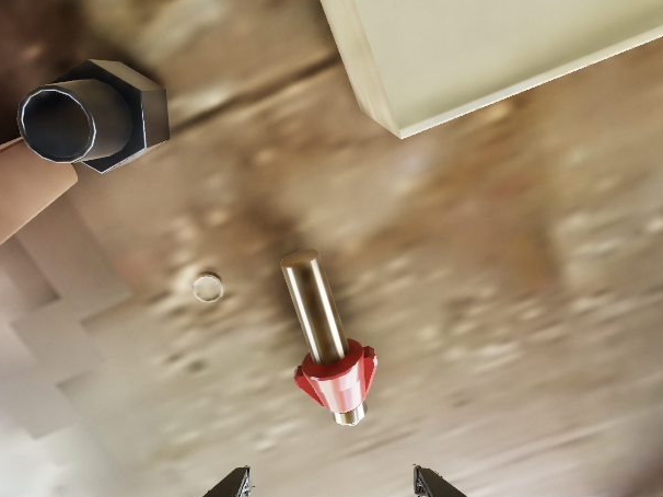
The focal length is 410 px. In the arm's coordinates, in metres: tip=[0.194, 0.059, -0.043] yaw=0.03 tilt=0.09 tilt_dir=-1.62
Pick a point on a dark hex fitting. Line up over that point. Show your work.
Dark hex fitting: pixel (118, 123)
Where the gripper would land: (324, 384)
Gap right in the image ≈ -0.043 m
Gap up in the image ≈ 0.069 m
Image right, in the arm's axes = (cos(yaw), sin(yaw)) = (cos(0.03), sin(0.03)) = (1.000, 0.030)
Image up, in the arm's axes = (-sin(yaw), cos(yaw)) = (-0.030, 1.000)
Move = gap right × image right + gap up × image up = -0.043 × (1.000, 0.030) + 0.069 × (-0.030, 1.000) = (-0.045, 0.068) m
New position = tip + move = (0.194, 0.059) + (-0.045, 0.068) = (0.149, 0.127) m
Distance to move = √((-0.045)² + 0.068²) = 0.082 m
Lined up before moving (within 0.02 m)? 0.082 ≥ 0.02, so no
